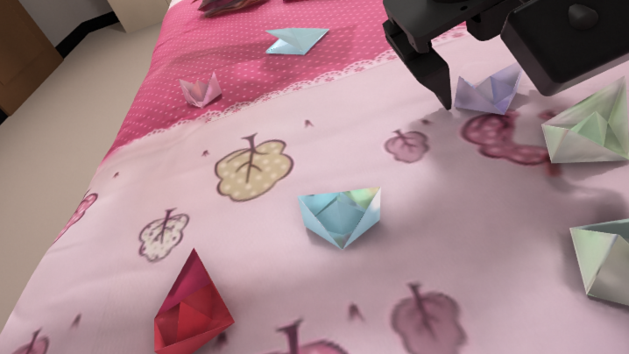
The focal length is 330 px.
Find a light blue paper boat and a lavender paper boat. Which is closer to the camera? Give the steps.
Light blue paper boat: at (354, 215), depth ≈ 22.0 cm
Lavender paper boat: at (490, 90), depth ≈ 27.4 cm
Compare the depths: 22.0 < 27.4
Closer: light blue paper boat
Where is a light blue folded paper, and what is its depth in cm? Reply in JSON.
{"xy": [300, 38], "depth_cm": 49.8}
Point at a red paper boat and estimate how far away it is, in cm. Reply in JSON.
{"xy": [196, 298], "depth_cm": 20.1}
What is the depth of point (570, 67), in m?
0.142
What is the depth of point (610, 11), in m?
0.139
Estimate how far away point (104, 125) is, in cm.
166.4
